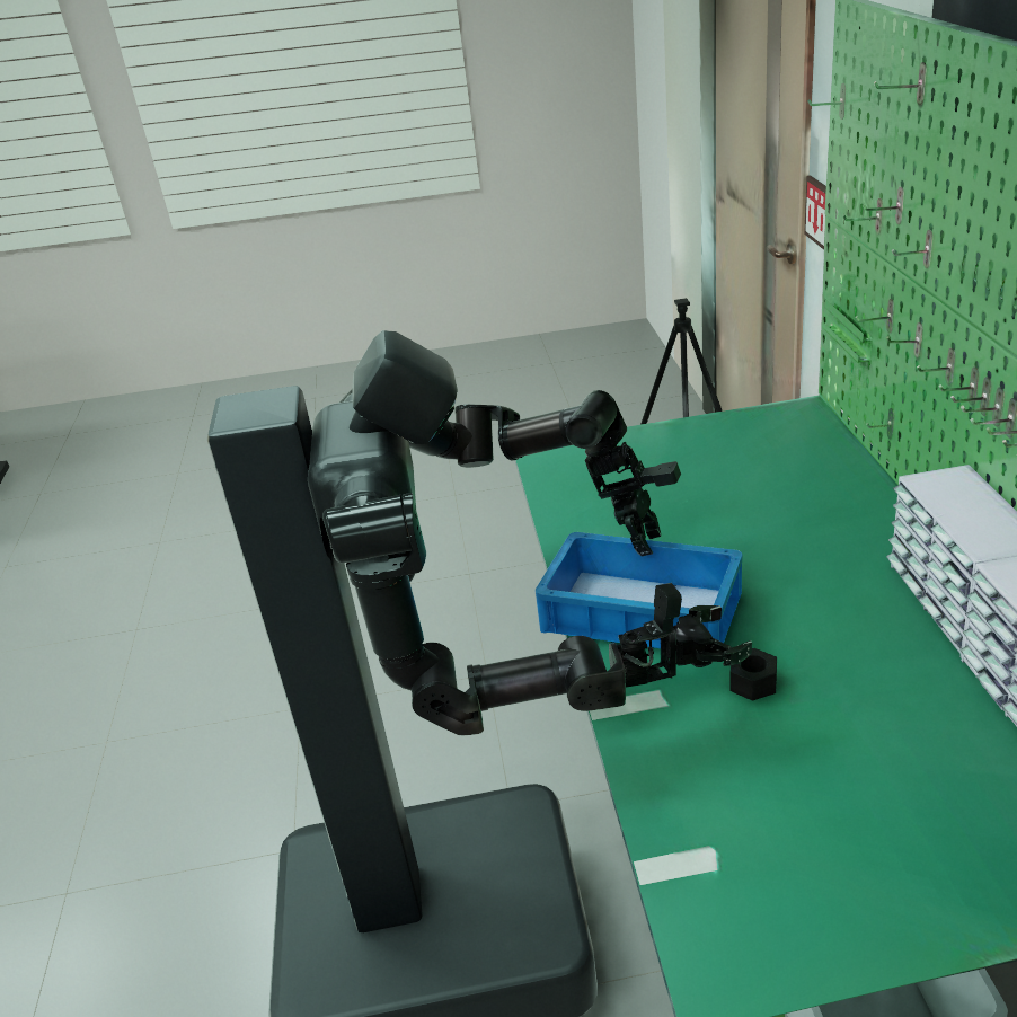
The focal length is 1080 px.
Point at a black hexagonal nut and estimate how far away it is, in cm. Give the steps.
Location: (761, 670)
Edges: (729, 674), (776, 674)
Apparent size = 776 - 729 = 47 px
Actual size: about 8.7 cm
Distance from the camera = focal length * actual size / apparent size = 1080 * 8.7 / 47 = 199.9 cm
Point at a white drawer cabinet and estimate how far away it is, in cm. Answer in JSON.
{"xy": [1007, 647], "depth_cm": 187.7}
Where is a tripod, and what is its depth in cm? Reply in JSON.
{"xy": [683, 320], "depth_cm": 332.2}
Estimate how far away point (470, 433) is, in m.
2.226
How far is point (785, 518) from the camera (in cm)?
253.0
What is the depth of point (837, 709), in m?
1.976
